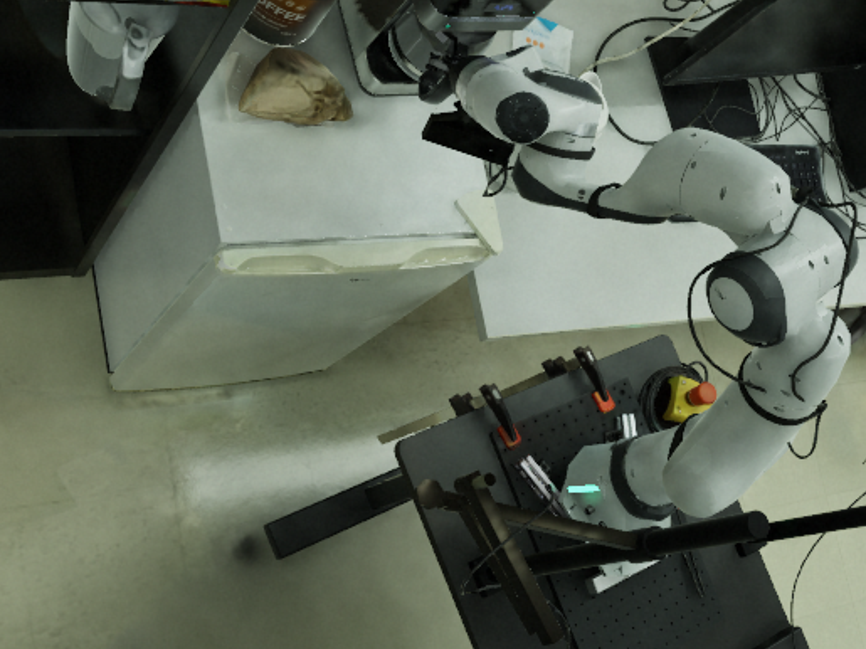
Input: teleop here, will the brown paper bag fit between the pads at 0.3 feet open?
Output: no
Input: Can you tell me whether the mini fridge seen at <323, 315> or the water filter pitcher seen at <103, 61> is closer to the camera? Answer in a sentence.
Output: The water filter pitcher is nearer.
